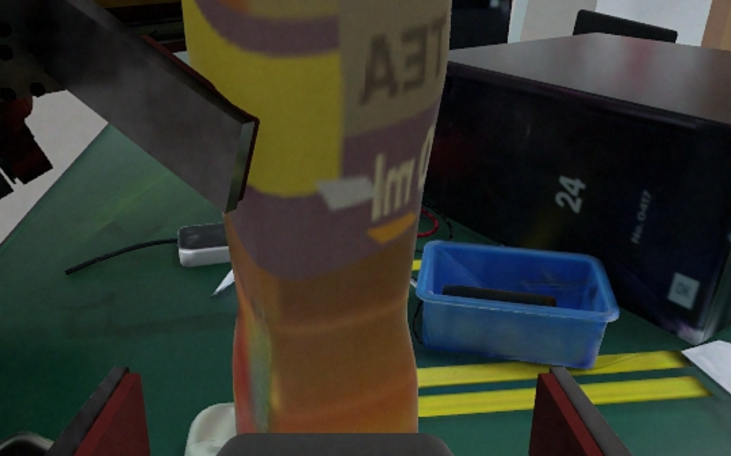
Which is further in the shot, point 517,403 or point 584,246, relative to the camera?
point 584,246

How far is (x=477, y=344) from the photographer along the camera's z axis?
474mm

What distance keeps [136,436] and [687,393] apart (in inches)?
17.00

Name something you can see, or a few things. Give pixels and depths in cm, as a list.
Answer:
- blue basket (534, 330): 45.9 cm

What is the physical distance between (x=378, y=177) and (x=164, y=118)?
0.05m

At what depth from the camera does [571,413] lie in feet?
0.41

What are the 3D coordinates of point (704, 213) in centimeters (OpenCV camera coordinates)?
(25.6, -1.1, 46.3)

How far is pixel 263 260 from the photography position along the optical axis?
153 millimetres

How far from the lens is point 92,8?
14.5 centimetres

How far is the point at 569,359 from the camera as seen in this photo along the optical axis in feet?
1.52

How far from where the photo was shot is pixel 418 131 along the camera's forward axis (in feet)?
0.49

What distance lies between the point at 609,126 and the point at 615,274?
13.0 cm

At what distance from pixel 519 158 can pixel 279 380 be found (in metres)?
0.48

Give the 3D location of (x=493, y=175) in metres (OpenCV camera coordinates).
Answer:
(0.134, -0.055, 0.636)

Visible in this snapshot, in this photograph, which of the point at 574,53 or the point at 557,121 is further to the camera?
the point at 574,53

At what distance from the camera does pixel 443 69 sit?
146 mm

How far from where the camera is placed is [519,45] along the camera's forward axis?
0.75 meters

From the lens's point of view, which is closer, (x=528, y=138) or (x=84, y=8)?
(x=84, y=8)
